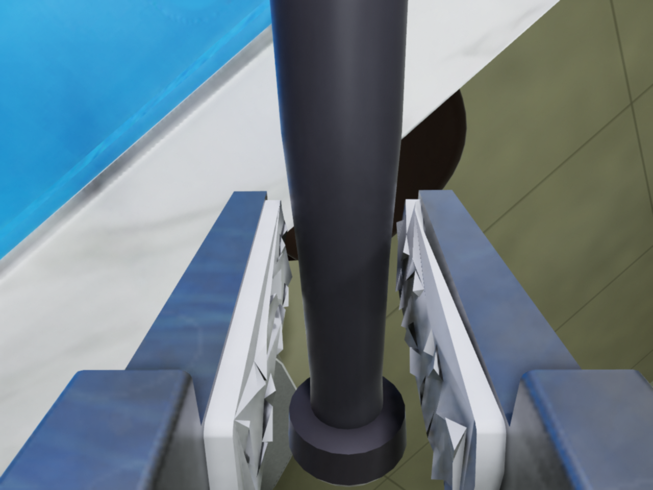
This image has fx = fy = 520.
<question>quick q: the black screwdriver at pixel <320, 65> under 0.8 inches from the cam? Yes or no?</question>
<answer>no</answer>
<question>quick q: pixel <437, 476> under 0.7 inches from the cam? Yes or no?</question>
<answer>no</answer>
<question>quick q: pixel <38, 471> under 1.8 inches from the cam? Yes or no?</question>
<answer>yes</answer>
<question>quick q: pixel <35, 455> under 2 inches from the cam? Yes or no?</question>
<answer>yes</answer>
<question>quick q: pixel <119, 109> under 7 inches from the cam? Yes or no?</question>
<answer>yes</answer>
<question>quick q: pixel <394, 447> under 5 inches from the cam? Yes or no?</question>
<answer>yes</answer>
